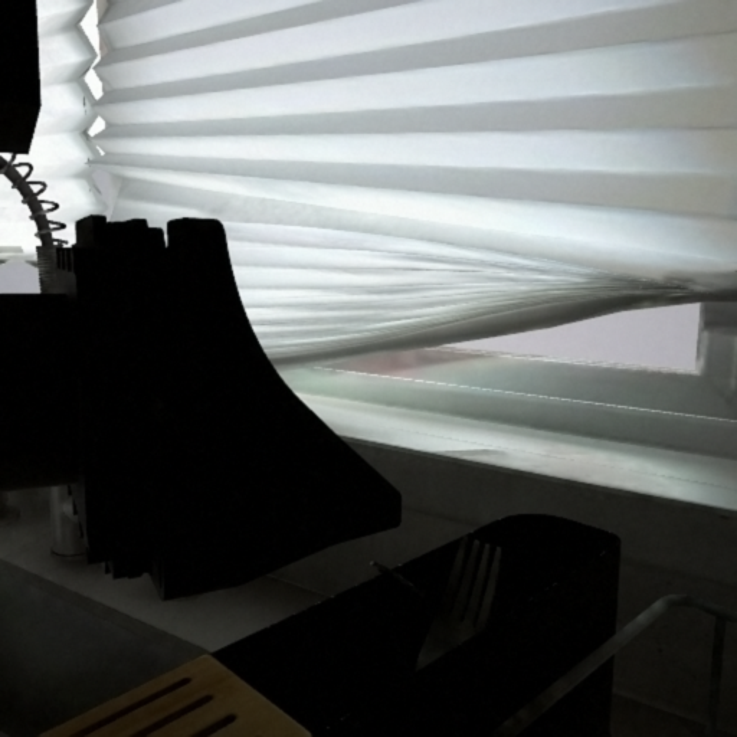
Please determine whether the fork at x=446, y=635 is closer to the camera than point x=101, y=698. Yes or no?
yes
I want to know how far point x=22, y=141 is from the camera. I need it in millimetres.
205 mm
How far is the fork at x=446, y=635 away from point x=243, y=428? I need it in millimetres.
140 mm
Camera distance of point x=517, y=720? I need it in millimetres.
242 mm
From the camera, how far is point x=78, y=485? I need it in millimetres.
196 mm
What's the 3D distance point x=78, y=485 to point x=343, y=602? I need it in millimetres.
131 mm
